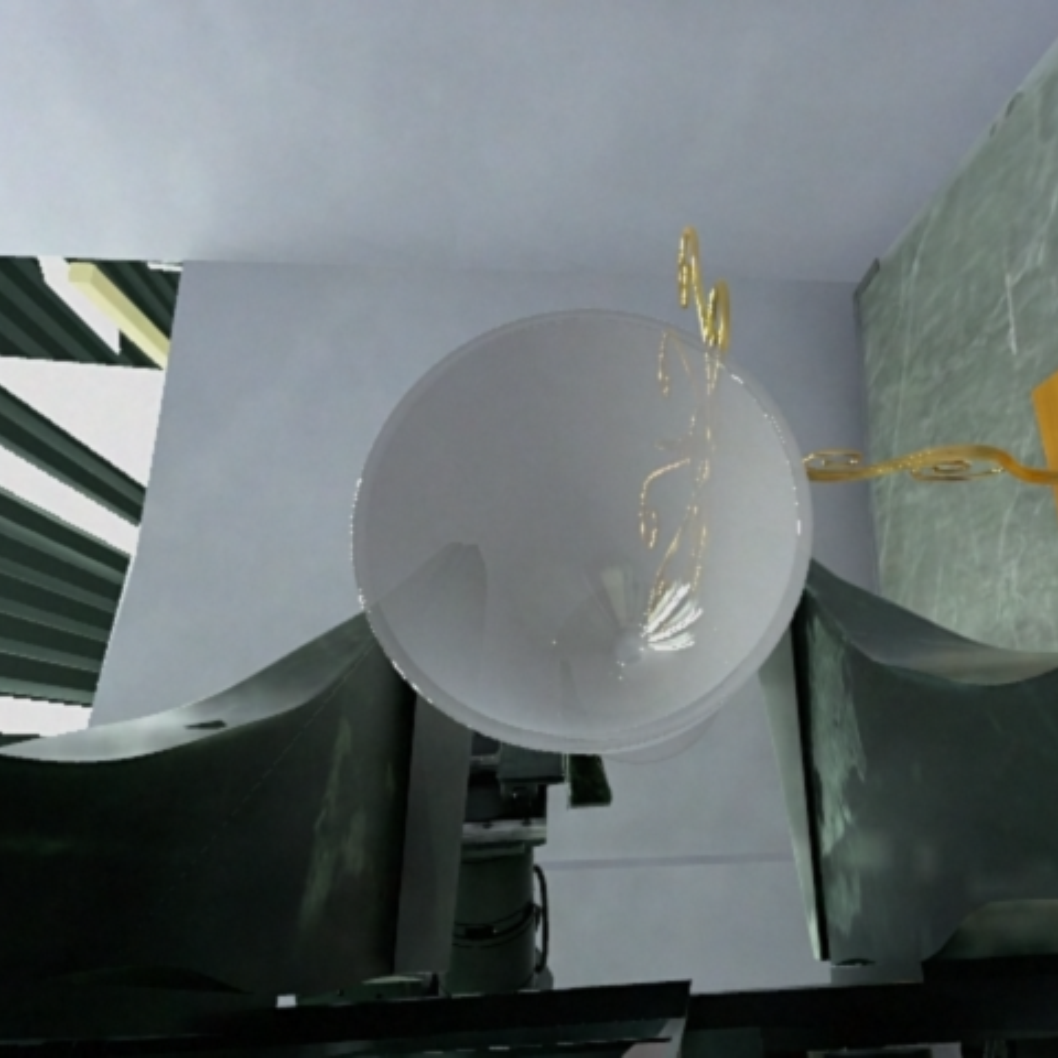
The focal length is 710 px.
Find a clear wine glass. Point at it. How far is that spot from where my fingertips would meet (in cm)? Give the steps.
Where the fingertips would meet: pixel (610, 518), depth ≈ 14.2 cm
Clear wine glass: pixel (611, 532), depth ≈ 16.5 cm
Forward = object depth - fingertip depth = 16.5 - 14.2 = 2.3 cm
Right of the fingertips ≈ 0.0 cm
Down from the fingertips ≈ 0.3 cm
Straight-line distance = sqrt(forward^2 + right^2 + down^2) = sqrt(2.3^2 + 0.0^2 + 0.3^2) = 2.3 cm
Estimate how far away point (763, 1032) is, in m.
0.068
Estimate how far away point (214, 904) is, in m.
0.061
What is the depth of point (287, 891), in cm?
7.3
